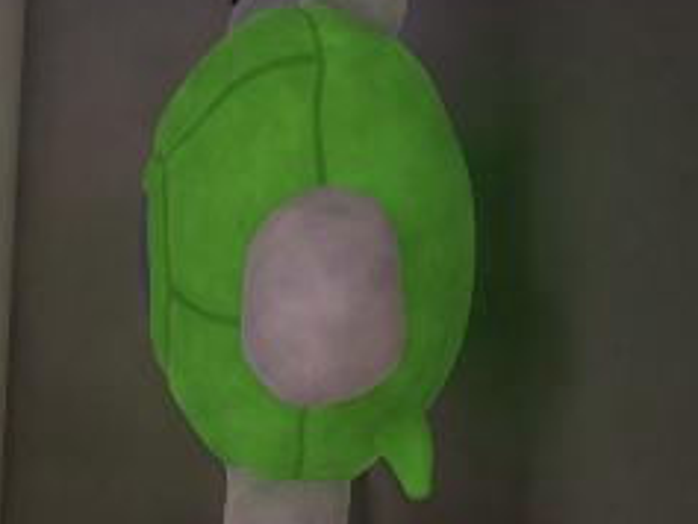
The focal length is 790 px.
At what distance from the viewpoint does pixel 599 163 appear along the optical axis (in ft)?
0.59

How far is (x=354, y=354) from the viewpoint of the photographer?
171mm

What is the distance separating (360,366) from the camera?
0.17m

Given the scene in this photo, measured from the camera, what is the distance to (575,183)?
192mm

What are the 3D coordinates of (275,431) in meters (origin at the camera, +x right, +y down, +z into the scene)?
(-0.020, 0.045, 0.218)

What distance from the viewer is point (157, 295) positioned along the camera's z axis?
0.23 metres

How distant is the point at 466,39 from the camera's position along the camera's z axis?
0.27 meters

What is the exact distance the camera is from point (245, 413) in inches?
8.54

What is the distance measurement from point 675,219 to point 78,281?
0.32 meters

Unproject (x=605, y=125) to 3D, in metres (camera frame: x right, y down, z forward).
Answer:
(0.057, -0.031, 0.178)

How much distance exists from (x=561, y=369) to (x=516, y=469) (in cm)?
4.2

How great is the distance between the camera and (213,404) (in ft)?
0.73

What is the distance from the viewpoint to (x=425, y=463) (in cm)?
21.6

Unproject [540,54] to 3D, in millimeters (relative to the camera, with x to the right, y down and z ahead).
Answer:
(52, -56, 212)
